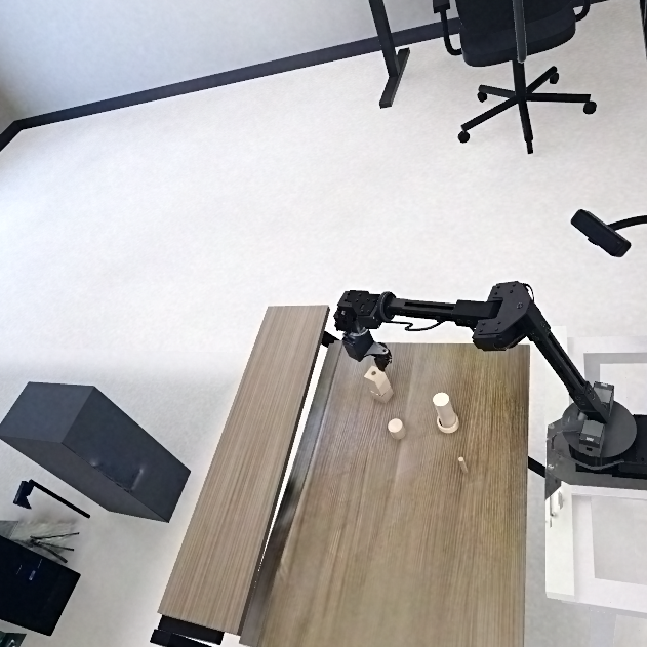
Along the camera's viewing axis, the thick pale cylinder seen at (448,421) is 103.9 cm out.
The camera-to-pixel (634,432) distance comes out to 86.7 cm.
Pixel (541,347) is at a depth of 77.6 cm.
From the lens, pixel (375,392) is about 113.6 cm away.
